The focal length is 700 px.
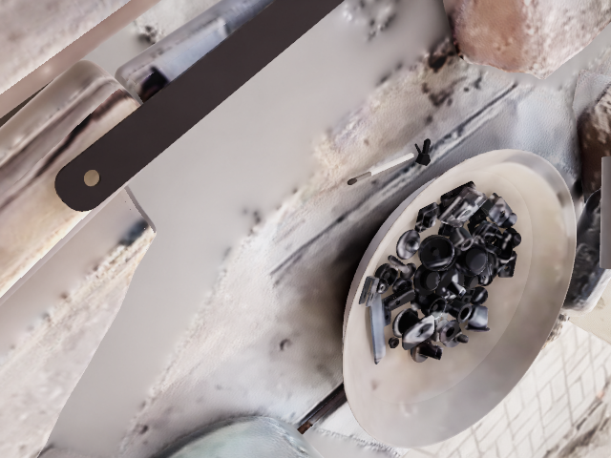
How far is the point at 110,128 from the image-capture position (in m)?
0.199

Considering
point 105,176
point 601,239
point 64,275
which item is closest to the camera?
point 601,239

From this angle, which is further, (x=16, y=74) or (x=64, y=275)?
(x=64, y=275)

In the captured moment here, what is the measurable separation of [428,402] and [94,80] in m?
0.365

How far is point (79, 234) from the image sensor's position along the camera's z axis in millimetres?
242

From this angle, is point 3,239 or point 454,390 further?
point 454,390

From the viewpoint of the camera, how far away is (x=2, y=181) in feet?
0.631

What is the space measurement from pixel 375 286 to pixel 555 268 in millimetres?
154

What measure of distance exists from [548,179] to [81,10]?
34.3 cm

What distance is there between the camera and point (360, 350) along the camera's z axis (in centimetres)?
44.1

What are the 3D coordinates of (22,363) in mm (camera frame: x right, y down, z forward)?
(-99, 47, 249)

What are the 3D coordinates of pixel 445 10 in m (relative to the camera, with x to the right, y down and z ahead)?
(0.079, -0.123, 0.392)

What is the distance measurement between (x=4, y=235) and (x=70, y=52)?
0.053 m

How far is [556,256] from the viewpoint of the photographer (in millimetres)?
494

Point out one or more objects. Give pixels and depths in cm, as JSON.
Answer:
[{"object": "black flat blade", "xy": [298, 18], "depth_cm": 22.3}, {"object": "small black scrap", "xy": [499, 250], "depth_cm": 47.3}]

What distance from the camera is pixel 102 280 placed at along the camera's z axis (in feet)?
0.832

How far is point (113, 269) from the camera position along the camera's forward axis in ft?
0.835

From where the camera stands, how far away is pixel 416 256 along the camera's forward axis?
0.458m
